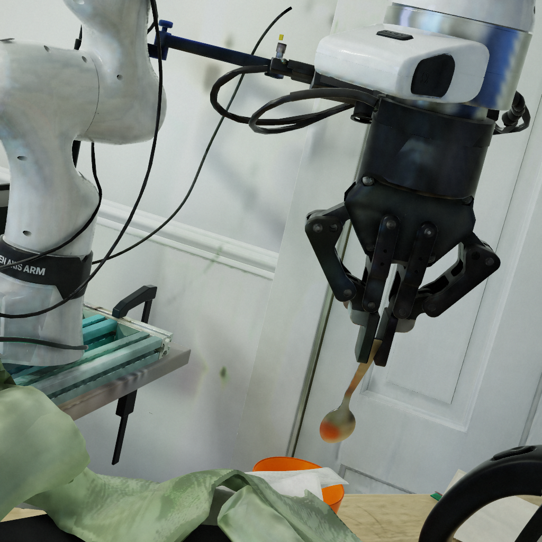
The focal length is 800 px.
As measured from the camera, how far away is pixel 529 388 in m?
1.53

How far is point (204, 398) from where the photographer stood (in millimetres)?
1820

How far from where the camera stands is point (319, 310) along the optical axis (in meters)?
1.66

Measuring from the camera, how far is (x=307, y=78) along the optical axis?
1.856 ft

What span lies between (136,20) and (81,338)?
41.6 centimetres

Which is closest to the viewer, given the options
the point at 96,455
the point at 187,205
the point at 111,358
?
the point at 111,358

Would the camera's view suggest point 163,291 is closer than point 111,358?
No

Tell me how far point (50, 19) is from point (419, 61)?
163.4 centimetres

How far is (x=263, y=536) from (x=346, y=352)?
1.42 m

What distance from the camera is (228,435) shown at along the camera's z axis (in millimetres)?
1807

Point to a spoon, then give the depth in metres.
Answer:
[341, 428], 0.623 metres

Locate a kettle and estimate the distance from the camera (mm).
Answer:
(471, 492), 557 mm

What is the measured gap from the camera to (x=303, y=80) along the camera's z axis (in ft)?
1.88

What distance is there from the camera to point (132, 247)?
57.89 inches

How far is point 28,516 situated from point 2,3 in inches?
61.79

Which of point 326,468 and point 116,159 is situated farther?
point 116,159

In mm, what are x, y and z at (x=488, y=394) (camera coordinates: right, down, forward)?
(426, 242, 1565)

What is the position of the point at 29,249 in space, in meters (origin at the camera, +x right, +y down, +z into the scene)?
(-0.297, -0.026, 0.982)

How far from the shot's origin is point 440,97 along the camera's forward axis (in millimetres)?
438
